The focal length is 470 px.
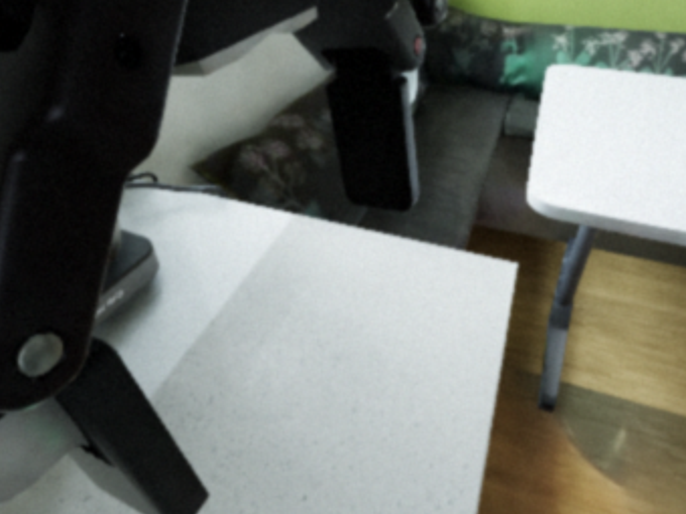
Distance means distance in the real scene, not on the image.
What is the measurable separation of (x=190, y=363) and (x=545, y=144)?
94.4 cm

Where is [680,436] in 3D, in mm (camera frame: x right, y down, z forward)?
(946, 494, 1313)

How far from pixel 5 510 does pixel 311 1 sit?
1.379ft

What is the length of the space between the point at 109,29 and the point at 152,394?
0.425m

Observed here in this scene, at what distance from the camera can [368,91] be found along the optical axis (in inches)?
4.65

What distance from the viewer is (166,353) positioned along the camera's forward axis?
1.487ft

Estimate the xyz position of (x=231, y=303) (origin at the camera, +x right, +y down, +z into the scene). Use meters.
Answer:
(-0.112, 0.045, 0.498)

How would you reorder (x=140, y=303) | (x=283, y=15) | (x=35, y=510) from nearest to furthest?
(x=283, y=15) → (x=35, y=510) → (x=140, y=303)

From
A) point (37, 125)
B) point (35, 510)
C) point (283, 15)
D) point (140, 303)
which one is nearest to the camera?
point (37, 125)

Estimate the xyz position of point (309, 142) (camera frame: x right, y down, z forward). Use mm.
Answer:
(-76, -278, 1115)

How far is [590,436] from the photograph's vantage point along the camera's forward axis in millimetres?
1328

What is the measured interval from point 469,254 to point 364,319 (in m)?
0.154

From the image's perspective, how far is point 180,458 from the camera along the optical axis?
7.1 cm

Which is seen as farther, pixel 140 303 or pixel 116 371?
pixel 140 303

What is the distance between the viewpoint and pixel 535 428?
4.442ft

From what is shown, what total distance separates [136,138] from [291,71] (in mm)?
1318

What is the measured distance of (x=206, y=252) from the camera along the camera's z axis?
56.0cm

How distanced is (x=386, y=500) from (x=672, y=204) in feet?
2.789

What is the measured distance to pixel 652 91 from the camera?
1297 millimetres

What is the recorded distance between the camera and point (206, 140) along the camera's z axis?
1.007 m

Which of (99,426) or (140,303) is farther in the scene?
(140,303)

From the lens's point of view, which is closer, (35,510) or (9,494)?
(9,494)

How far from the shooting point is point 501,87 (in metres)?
1.842
